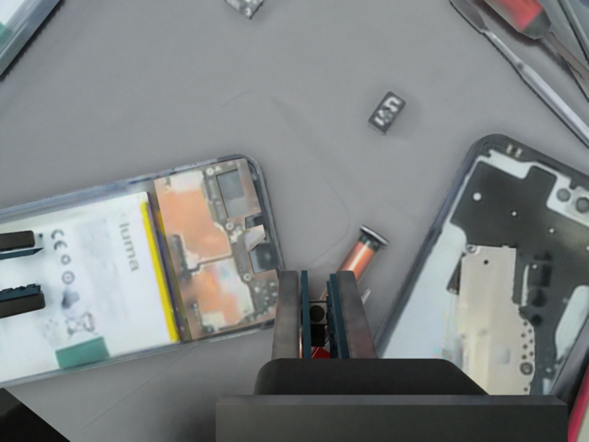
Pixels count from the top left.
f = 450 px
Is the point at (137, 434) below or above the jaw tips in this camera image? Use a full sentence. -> The point at (137, 434) appears below the jaw tips in the camera image.
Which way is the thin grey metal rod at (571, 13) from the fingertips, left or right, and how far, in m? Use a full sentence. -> The sideways correction needed to align the end effector with the thin grey metal rod at (571, 13) is 0.106 m to the right.
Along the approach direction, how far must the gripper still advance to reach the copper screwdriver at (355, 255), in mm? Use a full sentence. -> Along where the gripper points, the separation between its tips and the copper screwdriver at (355, 255) is 28 mm.
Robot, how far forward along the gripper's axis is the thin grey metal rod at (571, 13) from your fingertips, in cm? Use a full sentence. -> Projected onto the approach axis, the distance from the fingertips to the thin grey metal rod at (571, 13) comes to 7.3 cm.
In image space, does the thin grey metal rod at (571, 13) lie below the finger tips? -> No.
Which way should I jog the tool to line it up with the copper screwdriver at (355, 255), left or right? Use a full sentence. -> The copper screwdriver at (355, 255) lies to the gripper's right.
